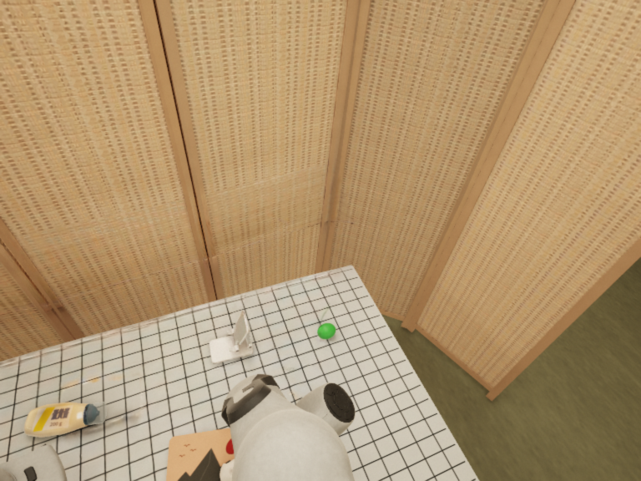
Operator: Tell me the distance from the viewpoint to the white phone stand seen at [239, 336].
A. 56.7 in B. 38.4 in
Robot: B
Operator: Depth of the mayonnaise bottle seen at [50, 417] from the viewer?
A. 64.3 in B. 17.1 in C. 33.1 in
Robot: C
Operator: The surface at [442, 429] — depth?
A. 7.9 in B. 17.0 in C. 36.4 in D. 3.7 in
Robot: C
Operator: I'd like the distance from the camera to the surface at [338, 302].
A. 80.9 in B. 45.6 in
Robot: B
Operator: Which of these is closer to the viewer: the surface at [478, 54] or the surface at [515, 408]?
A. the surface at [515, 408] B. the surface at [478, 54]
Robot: B
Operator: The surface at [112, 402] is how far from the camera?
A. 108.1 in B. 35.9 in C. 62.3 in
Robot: B
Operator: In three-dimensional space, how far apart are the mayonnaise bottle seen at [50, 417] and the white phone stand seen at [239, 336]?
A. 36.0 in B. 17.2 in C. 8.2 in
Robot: B
